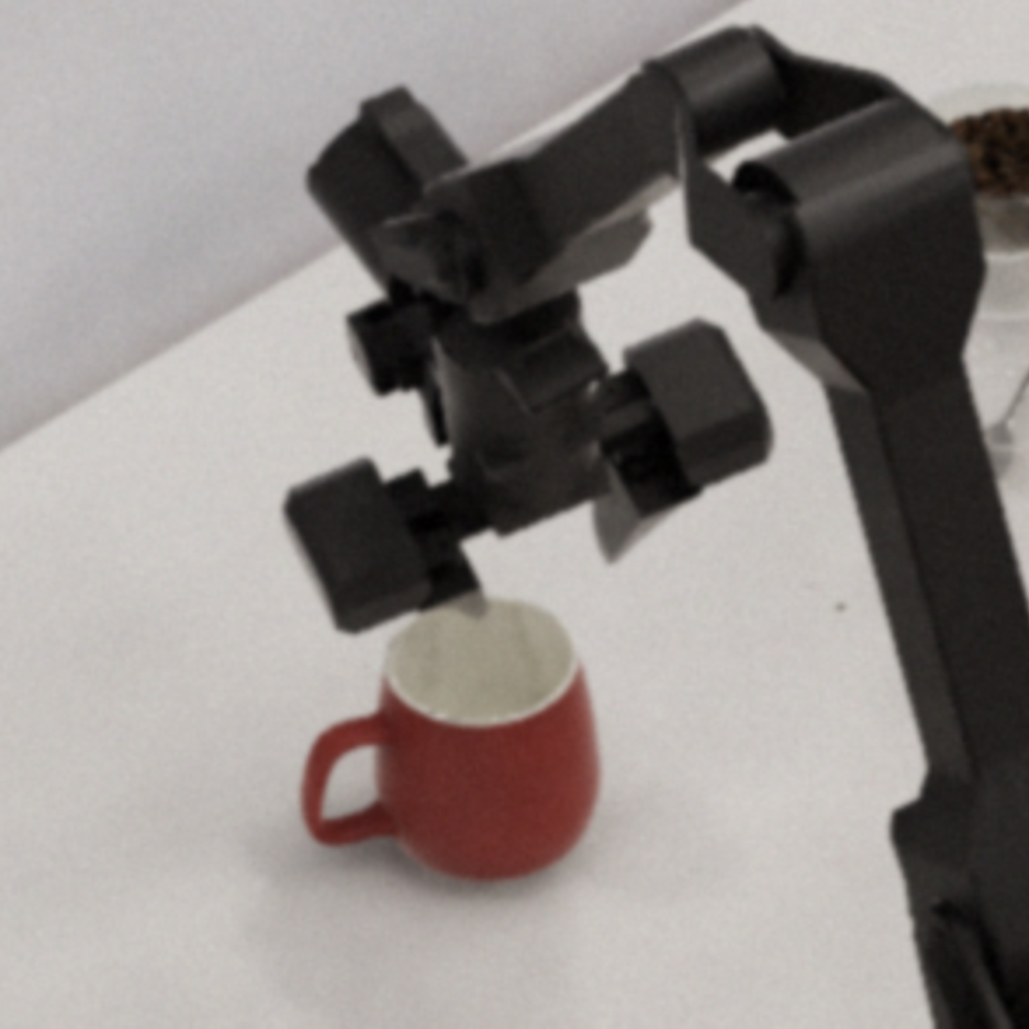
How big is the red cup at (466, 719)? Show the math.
Real span: about 11.4 cm
Edges: (429, 867), (499, 595)
Apparent span = sqrt((499 - 429)^2 + (867 - 595)^2) = 281 px
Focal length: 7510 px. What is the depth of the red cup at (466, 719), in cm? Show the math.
Distance from the camera = focal length * real span / apparent span = 7510 * 11.4 / 281 = 304.7 cm
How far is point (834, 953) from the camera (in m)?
3.008
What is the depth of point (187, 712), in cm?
314.4
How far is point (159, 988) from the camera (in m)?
3.015
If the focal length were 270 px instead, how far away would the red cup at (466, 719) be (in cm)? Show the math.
Distance from the camera = focal length * real span / apparent span = 270 * 11.4 / 281 = 11.0 cm
